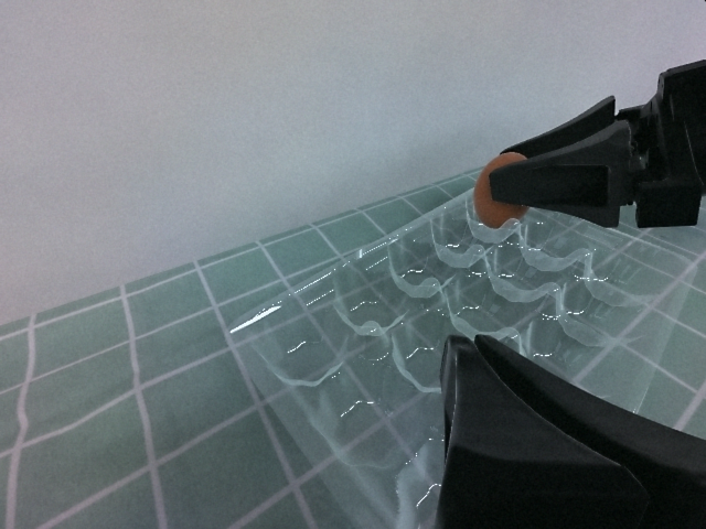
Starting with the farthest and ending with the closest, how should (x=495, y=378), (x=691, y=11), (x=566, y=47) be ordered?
(x=691, y=11) > (x=566, y=47) > (x=495, y=378)

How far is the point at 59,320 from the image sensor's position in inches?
7.41

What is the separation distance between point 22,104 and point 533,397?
23.2 centimetres

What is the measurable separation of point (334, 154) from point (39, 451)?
238 mm

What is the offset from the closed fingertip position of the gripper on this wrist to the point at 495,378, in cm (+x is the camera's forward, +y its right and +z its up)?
(-3.6, -0.5, 0.5)

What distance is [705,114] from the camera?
0.146 m

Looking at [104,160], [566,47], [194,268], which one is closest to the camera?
[104,160]

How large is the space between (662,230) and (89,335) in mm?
439

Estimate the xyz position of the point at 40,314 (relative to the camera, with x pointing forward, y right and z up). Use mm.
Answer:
(192, -192, -31)

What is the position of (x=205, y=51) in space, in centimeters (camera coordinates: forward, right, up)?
(17.0, -8.0, 11.6)

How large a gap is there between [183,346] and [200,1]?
180 millimetres

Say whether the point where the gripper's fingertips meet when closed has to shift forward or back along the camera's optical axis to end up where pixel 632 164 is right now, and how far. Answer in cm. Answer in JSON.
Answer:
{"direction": "forward", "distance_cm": 4.6}

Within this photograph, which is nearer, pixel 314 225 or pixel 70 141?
pixel 70 141

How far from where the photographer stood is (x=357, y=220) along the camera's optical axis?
0.894ft

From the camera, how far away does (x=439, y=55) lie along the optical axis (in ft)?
0.832

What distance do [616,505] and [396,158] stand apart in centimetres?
28.3

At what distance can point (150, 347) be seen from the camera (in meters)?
0.175

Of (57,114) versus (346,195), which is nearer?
(57,114)

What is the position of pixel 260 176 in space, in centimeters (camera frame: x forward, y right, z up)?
(22.7, -6.7, 6.4)

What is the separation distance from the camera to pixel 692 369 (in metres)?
0.171

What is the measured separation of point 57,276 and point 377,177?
9.55 inches

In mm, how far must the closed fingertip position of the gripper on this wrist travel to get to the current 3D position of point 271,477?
94

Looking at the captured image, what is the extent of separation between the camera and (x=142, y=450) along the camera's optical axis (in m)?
0.136

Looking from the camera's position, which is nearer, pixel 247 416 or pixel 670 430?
pixel 670 430

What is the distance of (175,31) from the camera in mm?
159

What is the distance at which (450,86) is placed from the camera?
10.94 inches

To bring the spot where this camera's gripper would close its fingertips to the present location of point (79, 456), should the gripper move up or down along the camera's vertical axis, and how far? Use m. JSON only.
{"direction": "down", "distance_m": 0.049}
